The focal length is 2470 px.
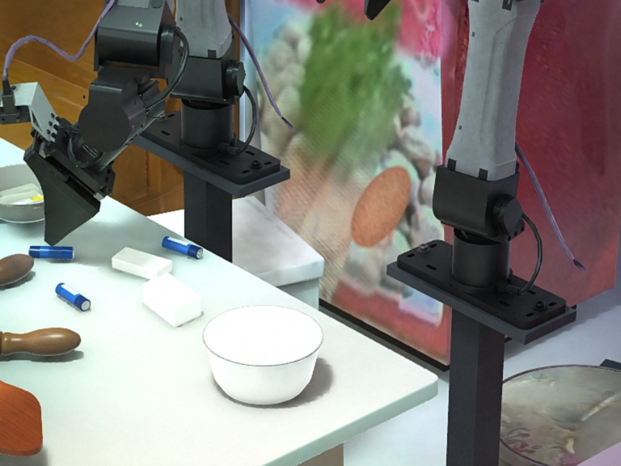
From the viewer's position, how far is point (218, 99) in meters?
2.913

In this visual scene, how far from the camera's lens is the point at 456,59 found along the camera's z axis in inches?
130.04

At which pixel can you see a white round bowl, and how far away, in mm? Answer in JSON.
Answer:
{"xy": [250, 353], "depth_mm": 2547}

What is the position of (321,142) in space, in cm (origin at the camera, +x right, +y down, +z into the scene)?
(1.6, -13.0, 355.5)

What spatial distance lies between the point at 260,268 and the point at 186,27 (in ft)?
1.450

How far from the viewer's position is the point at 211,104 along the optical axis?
9.624 ft

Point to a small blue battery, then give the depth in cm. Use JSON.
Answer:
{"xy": [38, 249], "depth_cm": 274.0}

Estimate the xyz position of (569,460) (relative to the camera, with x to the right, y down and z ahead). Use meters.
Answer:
(0.302, 0.266, 2.878)

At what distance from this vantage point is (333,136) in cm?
352.6

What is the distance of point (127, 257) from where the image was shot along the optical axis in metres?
2.722

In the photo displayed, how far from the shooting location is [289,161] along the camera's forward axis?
3633 millimetres

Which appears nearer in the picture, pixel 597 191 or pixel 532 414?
pixel 532 414

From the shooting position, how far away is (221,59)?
287.0cm

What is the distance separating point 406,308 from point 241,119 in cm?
37.8

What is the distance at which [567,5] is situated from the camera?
3.425 m

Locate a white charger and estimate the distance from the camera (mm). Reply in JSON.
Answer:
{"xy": [180, 302], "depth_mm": 2611}

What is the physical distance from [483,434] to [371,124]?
2.629ft

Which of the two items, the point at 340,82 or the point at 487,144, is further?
the point at 340,82

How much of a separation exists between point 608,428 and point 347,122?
73.7 centimetres
